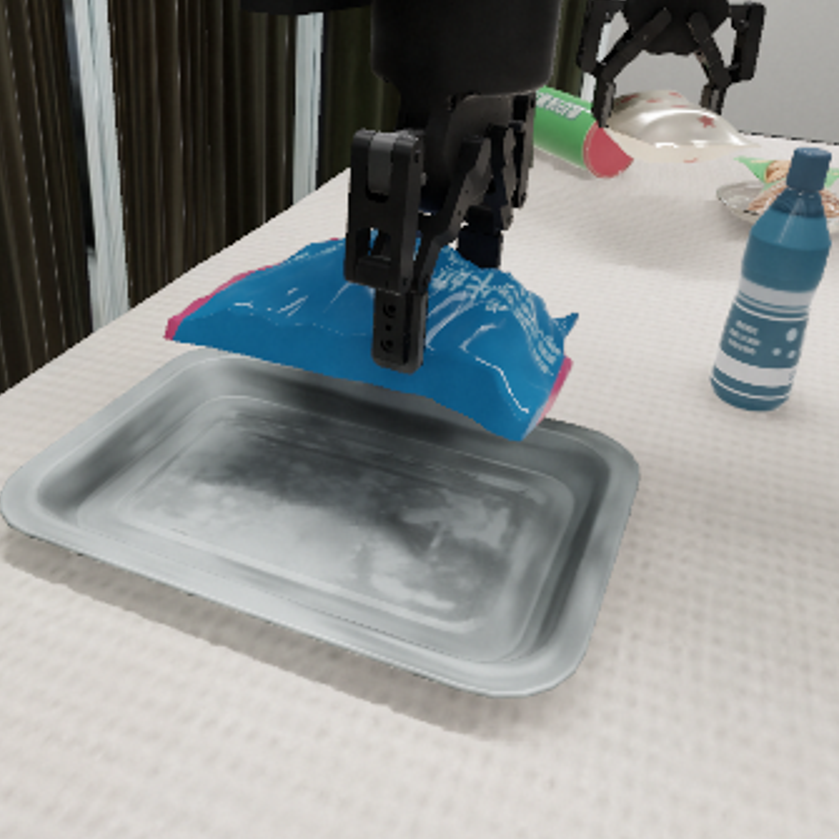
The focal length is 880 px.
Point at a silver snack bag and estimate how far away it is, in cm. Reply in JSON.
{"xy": [644, 118], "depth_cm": 69.3}
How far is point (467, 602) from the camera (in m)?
0.371
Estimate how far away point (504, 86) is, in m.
0.334
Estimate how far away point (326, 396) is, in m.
0.500
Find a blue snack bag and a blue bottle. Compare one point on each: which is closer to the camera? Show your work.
Blue snack bag: at (309, 311), depth: about 39.6 cm
Blue bottle: at (760, 309), depth: about 50.3 cm
Depths: 39.6 < 50.3
Closer to the camera: blue snack bag
